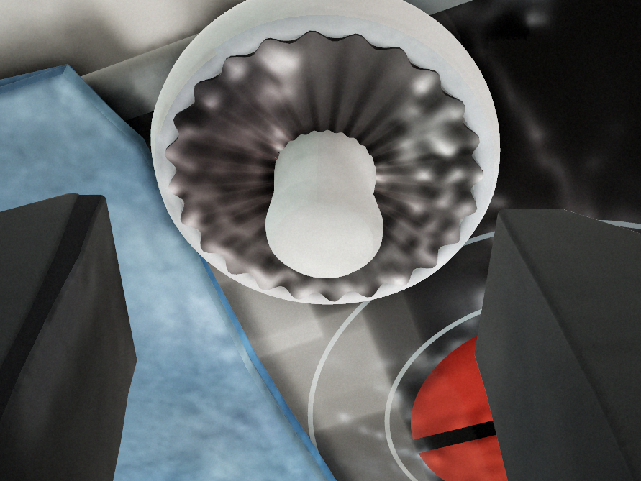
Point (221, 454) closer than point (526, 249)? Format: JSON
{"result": false}
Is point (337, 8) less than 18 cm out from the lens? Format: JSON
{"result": true}
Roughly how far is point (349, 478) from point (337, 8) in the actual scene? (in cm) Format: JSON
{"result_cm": 10.6}
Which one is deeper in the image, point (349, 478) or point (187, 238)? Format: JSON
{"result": "point (349, 478)"}
